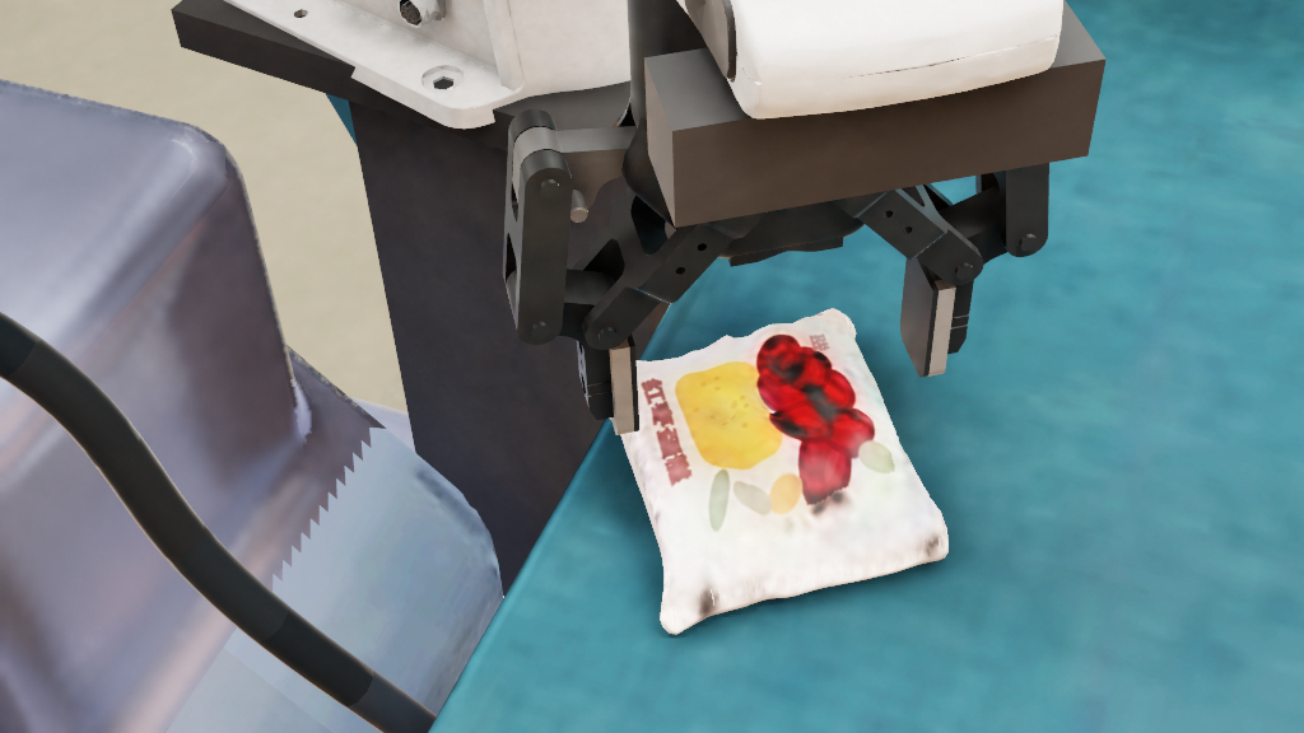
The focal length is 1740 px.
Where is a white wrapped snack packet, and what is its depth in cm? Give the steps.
Location: (800, 508)
Endpoints: (644, 501), (895, 429)
Apparent size = √((895 − 644)² + (501 − 429)²) = 261 px
Actual size ≈ 8.0 cm
Distance from the camera = focal length × actual size / apparent size = 1740 × 8.0 / 261 = 53.3 cm
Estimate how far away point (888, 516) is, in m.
0.525
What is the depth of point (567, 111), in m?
0.666
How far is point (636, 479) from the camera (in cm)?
54.7
